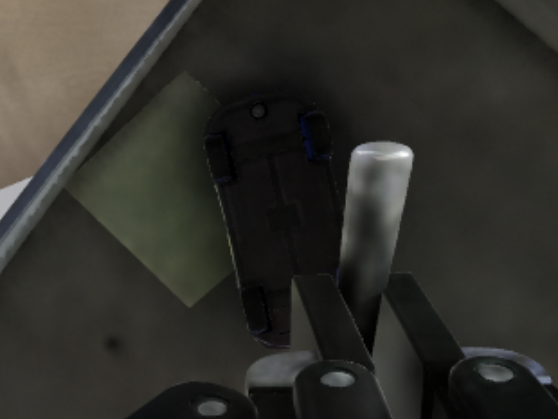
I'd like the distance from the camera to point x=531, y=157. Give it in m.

0.26 metres

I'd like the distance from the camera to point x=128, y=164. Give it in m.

0.26 metres

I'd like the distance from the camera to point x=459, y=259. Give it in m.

0.27 metres

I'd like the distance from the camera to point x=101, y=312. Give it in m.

0.28 metres

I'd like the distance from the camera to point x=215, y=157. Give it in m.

0.24 metres

